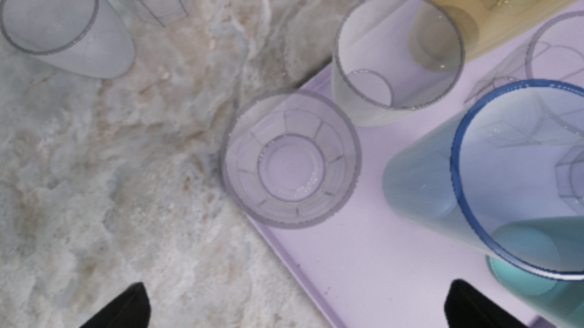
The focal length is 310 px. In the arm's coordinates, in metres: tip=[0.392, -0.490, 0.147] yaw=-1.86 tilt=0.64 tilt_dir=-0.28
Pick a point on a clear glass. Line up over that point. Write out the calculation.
Clear glass: at (66, 25)
Where the gripper would land: (294, 232)
Error right in the image ≈ -0.199 m
Error up in the image ≈ 0.183 m
Image right, in the arm's axes = (cos(yaw), sin(yaw)) = (cos(-1.86), sin(-1.86)) = (-0.285, -0.958)
Image up, in the arm's axes = (-sin(yaw), cos(yaw)) = (0.958, -0.285)
Move = error right × image right + error up × image up = -0.199 × (-0.285, -0.958) + 0.183 × (0.958, -0.285) = (0.232, 0.138) m
New position = tip + move = (0.392, -0.490) + (0.232, 0.138) = (0.624, -0.352) m
Length of the move = √(0.232² + 0.138²) = 0.270 m
Lined up to begin with (within 0.02 m)? 0.270 ≥ 0.02, so no
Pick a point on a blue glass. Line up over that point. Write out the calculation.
Blue glass: at (572, 201)
Where the gripper would land: (294, 232)
Error right in the image ≈ 0.143 m
Error up in the image ≈ 0.026 m
Image right, in the arm's axes = (cos(yaw), sin(yaw)) = (cos(-1.86), sin(-1.86)) = (-0.285, -0.958)
Image up, in the arm's axes = (-sin(yaw), cos(yaw)) = (0.958, -0.285)
Move = error right × image right + error up × image up = 0.143 × (-0.285, -0.958) + 0.026 × (0.958, -0.285) = (-0.016, -0.144) m
New position = tip + move = (0.392, -0.490) + (-0.016, -0.144) = (0.376, -0.634) m
Length of the move = √((-0.016)² + (-0.144)²) = 0.145 m
Lined up to begin with (within 0.02 m)? 0.145 ≥ 0.02, so no
